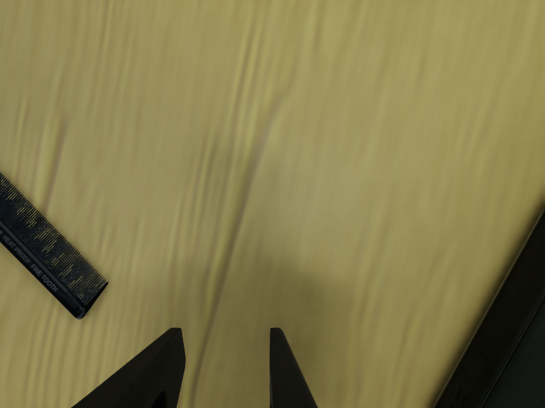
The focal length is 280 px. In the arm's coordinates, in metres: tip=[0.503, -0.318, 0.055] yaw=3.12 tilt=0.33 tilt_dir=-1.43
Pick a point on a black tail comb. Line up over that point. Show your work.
Black tail comb: at (37, 263)
Where the gripper would land: (255, 273)
Gap right in the image ~ -0.123 m
Gap up in the image ~ 0.005 m
Image right, in the arm's axes = (cos(yaw), sin(yaw)) = (cos(3.12), sin(3.12)) = (-1.000, 0.022)
Image up, in the arm's axes = (-sin(yaw), cos(yaw)) = (-0.022, -1.000)
Move = gap right * image right + gap up * image up = -0.123 * (-1.000, 0.022) + 0.005 * (-0.022, -1.000) = (0.123, -0.008) m
New position = tip + move = (0.503, -0.318) + (0.123, -0.008) = (0.626, -0.326) m
Length of the move = sqrt(0.123**2 + (-0.008)**2) = 0.123 m
Lined up before the move (within 0.02 m)? 0.123 >= 0.02, so no
